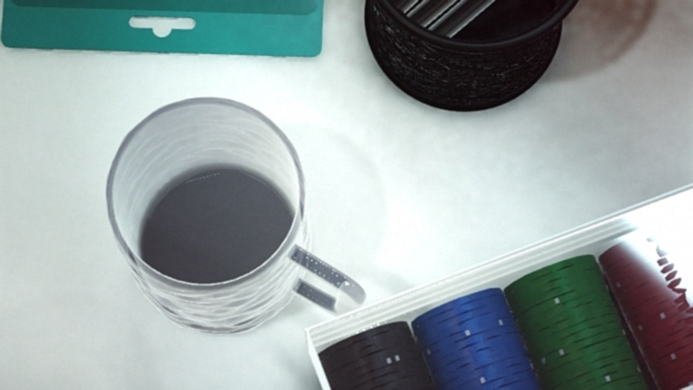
| the point at [364, 23] depth | 89 cm |
| range to the point at [357, 3] | 90 cm |
| the point at [459, 264] camera distance | 87 cm |
| the point at [25, 51] camera range | 89 cm |
